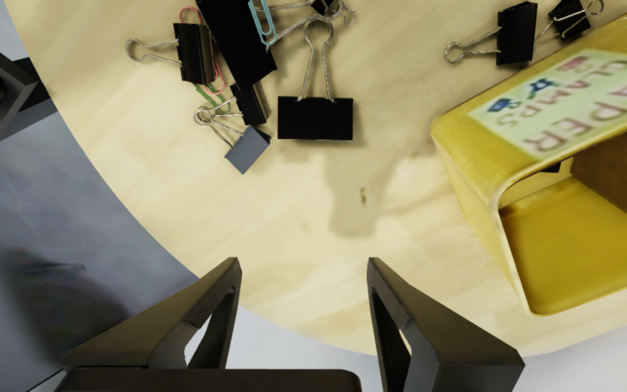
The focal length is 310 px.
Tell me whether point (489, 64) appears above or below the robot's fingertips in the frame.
above
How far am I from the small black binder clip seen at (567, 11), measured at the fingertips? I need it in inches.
8.7 in
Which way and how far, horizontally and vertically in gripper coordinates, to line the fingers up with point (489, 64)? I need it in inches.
4.9 in to the right and 3.3 in up
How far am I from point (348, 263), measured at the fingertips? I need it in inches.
6.4 in
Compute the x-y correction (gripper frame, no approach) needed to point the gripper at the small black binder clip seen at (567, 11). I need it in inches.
6.3 in to the right and 4.5 in up
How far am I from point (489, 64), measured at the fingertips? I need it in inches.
7.3 in
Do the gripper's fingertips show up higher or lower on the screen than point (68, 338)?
higher
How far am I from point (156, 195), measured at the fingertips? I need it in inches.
6.4 in
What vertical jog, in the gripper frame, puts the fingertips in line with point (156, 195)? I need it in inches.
0.5 in down
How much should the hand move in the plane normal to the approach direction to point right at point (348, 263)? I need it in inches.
1.6 in to the right and 4.0 in down
